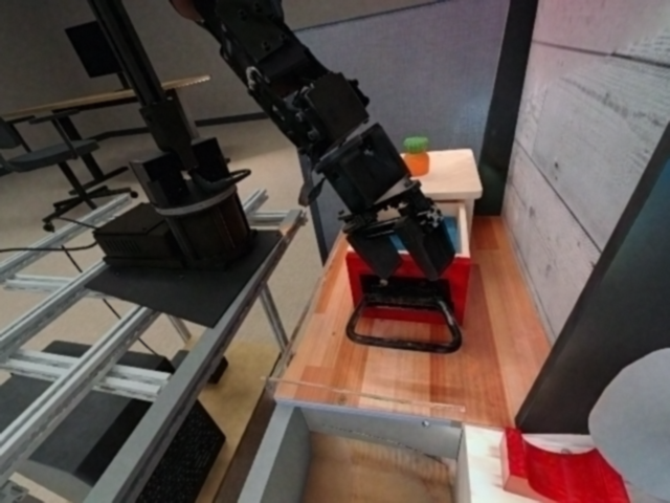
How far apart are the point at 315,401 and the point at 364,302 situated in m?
0.105

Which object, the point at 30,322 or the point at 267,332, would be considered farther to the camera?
the point at 267,332

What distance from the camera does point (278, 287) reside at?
126.7 centimetres

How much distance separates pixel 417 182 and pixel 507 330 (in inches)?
8.73

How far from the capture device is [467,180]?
0.377m

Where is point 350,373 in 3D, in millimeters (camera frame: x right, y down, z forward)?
(15, 120, 298)

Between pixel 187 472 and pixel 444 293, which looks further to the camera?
pixel 187 472

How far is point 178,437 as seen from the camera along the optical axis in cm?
49.3

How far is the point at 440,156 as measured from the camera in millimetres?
458

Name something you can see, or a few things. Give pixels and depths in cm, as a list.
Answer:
- orange toy (416, 153): 39.3 cm

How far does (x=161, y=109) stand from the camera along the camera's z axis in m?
0.303

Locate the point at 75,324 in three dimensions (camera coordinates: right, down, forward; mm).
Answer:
(-1086, 305, 1274)

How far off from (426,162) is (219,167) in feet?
0.856

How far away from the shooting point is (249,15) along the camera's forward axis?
0.183m

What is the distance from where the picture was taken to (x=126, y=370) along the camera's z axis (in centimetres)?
29.9

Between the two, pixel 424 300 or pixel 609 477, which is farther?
pixel 424 300

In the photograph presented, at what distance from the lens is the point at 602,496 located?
0.592 ft

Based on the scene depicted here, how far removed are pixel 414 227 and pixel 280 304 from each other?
1053mm
